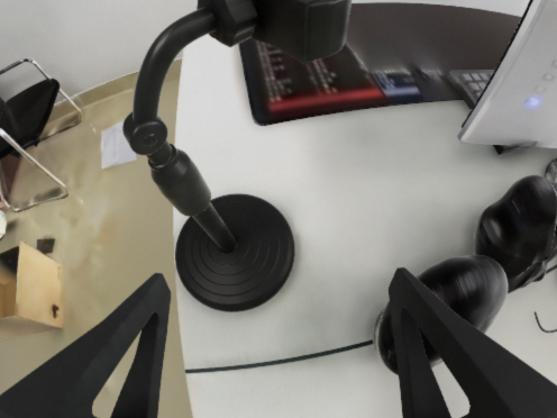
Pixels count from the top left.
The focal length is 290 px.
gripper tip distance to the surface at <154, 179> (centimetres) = 7.8
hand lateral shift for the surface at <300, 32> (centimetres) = right: 0.7
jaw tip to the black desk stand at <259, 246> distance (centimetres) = 13.9
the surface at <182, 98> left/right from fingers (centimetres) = left: 13.7
